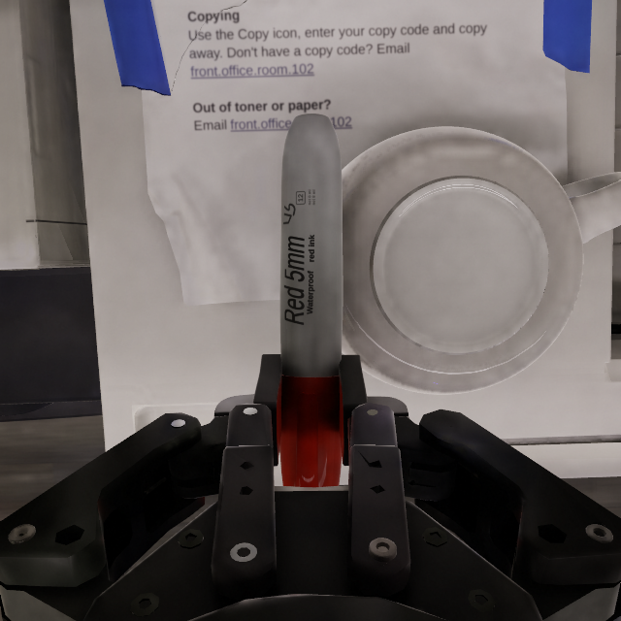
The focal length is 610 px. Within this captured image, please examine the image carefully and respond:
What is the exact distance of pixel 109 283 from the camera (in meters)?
0.32

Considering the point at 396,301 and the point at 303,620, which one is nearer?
the point at 303,620

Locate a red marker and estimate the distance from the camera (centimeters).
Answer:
[320, 246], 19.6 centimeters

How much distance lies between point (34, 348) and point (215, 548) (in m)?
0.42

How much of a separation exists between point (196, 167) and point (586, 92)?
7.99 inches

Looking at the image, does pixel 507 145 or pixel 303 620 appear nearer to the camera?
pixel 303 620

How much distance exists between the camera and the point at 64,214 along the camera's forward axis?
334mm

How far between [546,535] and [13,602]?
0.359ft

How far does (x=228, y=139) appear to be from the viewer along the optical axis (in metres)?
0.31

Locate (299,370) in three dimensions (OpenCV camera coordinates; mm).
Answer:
(-4, 20, 198)

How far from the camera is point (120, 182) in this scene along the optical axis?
0.31 m

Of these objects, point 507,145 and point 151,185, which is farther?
point 151,185

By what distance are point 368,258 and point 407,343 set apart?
0.119 ft

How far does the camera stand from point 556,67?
30.7 centimetres

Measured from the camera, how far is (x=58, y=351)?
0.48 metres

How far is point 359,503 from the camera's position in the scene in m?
0.12

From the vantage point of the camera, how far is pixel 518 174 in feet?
0.74

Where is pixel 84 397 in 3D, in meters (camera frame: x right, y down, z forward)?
(-0.187, 0.072, 0.502)
